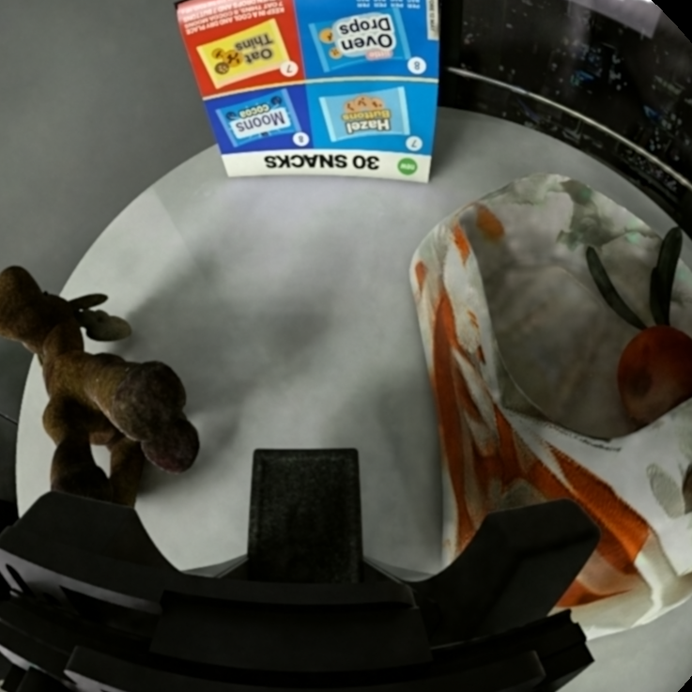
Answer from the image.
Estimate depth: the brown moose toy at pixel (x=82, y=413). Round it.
15 cm
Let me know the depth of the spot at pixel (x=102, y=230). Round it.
53 cm
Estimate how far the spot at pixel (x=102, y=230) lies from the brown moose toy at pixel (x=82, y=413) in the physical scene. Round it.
57 cm
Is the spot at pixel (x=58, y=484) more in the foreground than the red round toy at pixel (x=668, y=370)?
Yes
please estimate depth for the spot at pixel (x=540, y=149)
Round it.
43 cm
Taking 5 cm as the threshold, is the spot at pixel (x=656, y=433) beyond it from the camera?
Yes
